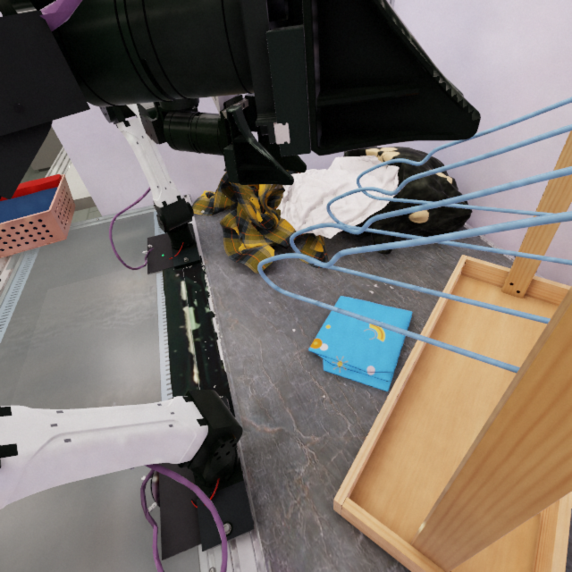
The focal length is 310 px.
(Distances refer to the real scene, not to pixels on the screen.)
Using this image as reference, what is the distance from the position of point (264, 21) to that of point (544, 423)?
204mm

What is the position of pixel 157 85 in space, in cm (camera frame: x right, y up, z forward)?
(-6.7, 10.6, 16.6)

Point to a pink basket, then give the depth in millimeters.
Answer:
(58, 228), 944 millimeters

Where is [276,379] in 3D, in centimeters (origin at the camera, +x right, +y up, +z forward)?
(-1.8, -17.4, 58.8)

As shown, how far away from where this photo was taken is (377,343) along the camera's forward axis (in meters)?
0.60

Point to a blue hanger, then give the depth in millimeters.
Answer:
(526, 142), 200 millimeters

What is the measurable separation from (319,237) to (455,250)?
0.35 metres

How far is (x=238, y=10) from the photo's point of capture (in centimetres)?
13.3

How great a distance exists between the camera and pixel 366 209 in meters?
0.78

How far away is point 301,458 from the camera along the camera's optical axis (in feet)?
1.60

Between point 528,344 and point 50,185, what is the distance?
4.532 feet

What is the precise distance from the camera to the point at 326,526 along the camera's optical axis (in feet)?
1.39

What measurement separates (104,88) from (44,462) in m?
0.27

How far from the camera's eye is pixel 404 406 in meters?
0.52

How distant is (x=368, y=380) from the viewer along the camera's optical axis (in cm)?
56.5

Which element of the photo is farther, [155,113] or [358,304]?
[358,304]

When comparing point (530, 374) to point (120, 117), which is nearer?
point (530, 374)

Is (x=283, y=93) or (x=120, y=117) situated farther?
(x=120, y=117)

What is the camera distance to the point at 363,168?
0.89 m
